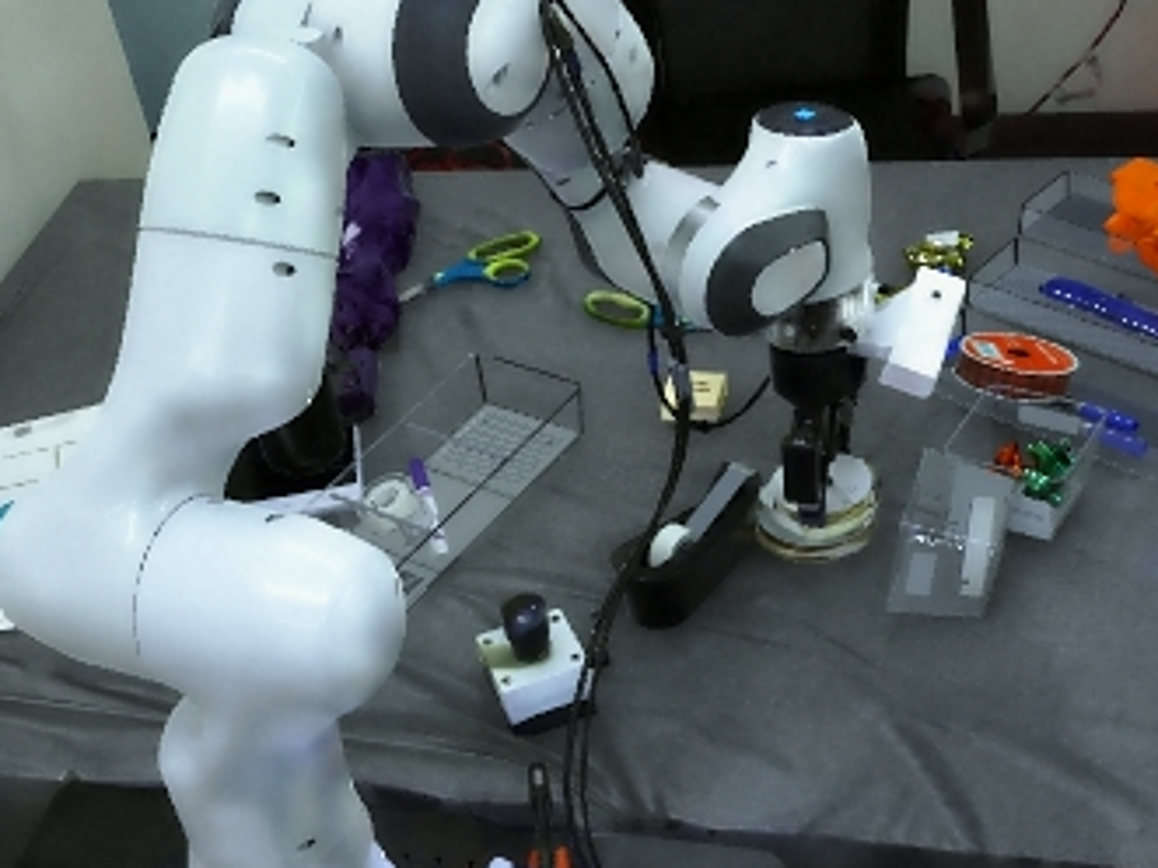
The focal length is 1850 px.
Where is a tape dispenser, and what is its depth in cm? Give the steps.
Pixel: (722, 516)
Endpoints: (631, 619), (760, 476)
Span in the image = sqrt((760 - 631)^2 + (619 - 476)^2) = 193 px
True span: about 16.2 cm
Distance = focal length * true span / span in the image = 1850 * 16.2 / 193 = 155.3 cm
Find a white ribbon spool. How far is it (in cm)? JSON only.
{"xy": [848, 516], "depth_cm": 152.3}
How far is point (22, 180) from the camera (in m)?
2.175
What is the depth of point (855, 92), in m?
2.580
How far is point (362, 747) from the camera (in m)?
1.472
